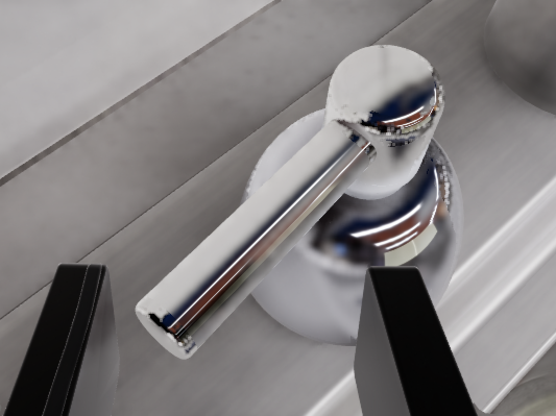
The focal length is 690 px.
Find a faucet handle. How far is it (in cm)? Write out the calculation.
Location: (396, 96)
Opposite edges: (177, 356), (426, 60)
Size in the image = √((426 - 177)² + (356 - 60)²) = 387 px
Actual size ≈ 6.9 cm
Distance = focal length × actual size / size in the image = 690 × 6.9 / 387 = 12.3 cm
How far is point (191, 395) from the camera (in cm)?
16.1
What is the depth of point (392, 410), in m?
0.083
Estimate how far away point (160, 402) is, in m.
0.160
